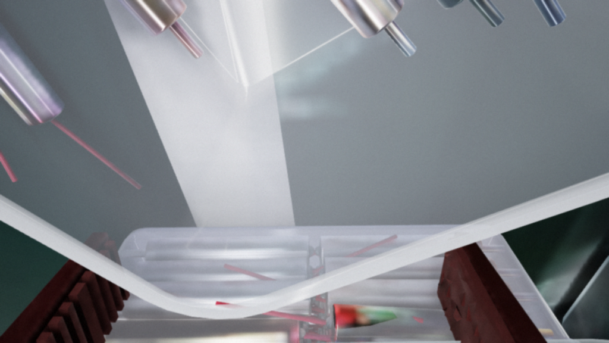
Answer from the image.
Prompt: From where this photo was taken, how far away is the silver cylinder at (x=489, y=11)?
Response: About 3.2 inches from the camera.

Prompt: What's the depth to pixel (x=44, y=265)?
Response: Roughly 7.1 inches.

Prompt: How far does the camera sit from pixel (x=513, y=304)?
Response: It's roughly 3.3 inches from the lens.

